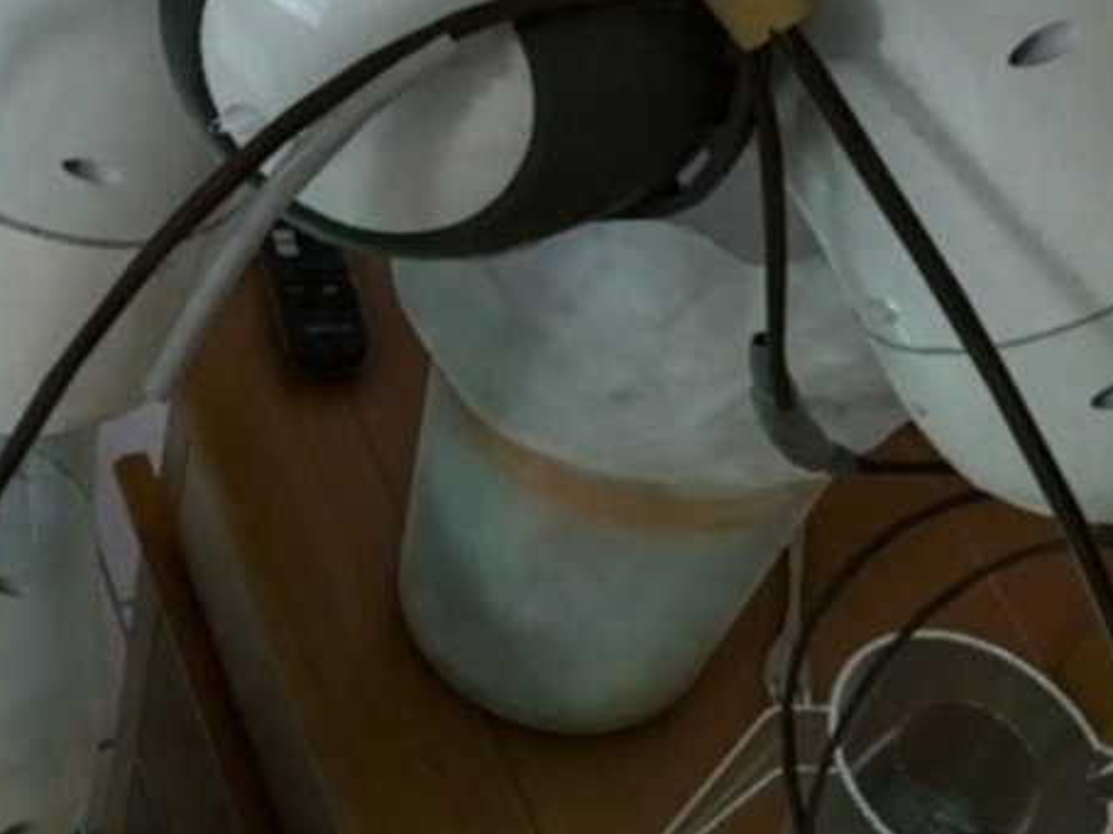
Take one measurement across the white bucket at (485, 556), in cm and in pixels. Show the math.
True size ≈ 16.0 cm
Edges: (406, 519), (736, 618)
Size in pixels = √((736 − 406)² + (618 − 519)²) = 345 px
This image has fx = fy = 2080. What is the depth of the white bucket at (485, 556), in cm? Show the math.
Distance = focal length × true size / size in pixels = 2080 × 16.0 / 345 = 96.5 cm
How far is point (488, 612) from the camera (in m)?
0.940
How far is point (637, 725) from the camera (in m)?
1.017
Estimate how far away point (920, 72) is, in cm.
42.2
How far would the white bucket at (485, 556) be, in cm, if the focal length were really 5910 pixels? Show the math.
Distance = focal length × true size / size in pixels = 5910 × 16.0 / 345 = 274.1 cm
